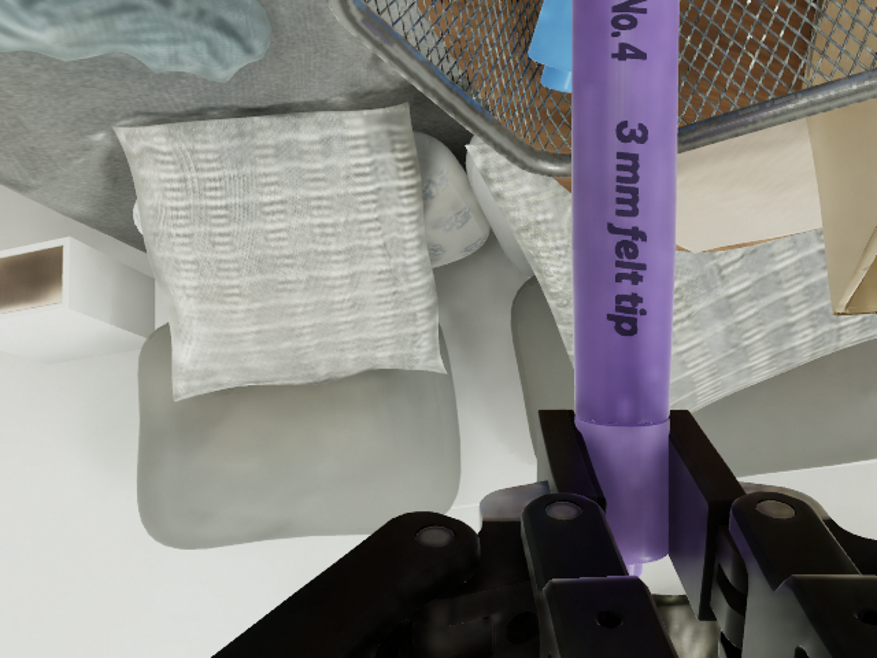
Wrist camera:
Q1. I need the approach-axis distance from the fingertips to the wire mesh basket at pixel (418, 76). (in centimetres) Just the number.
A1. 1.3

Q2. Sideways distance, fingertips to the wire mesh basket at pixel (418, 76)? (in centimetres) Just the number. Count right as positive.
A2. -3.8

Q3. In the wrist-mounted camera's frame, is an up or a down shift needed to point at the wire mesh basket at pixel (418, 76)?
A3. up

